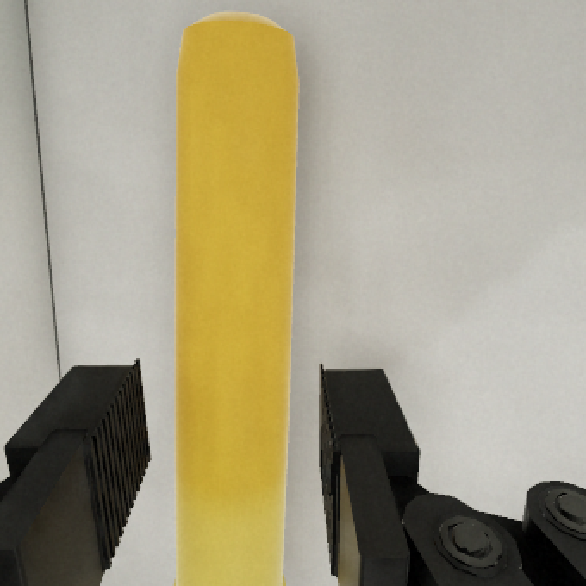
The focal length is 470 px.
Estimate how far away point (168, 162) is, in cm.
9.0
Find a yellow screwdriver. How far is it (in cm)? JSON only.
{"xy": [228, 68], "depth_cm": 6.0}
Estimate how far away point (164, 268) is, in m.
0.095
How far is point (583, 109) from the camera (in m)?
0.058
